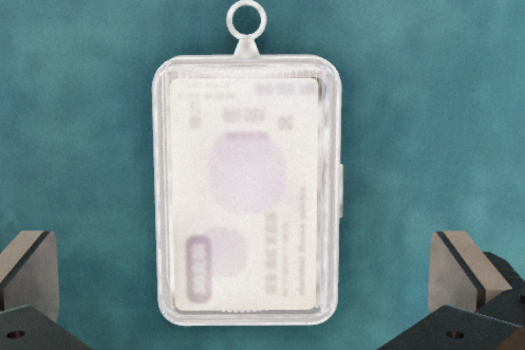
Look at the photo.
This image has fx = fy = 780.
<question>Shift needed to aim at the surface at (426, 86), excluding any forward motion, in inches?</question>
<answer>2.4 inches right and 1.2 inches up should do it.</answer>
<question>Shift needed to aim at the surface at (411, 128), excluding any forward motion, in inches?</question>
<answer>2.2 inches right and 0.6 inches up should do it.</answer>
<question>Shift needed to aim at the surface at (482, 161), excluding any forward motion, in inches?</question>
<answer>3.2 inches right and 0.1 inches up should do it.</answer>
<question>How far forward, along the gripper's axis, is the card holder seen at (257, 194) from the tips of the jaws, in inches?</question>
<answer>Something like 2.5 inches.</answer>
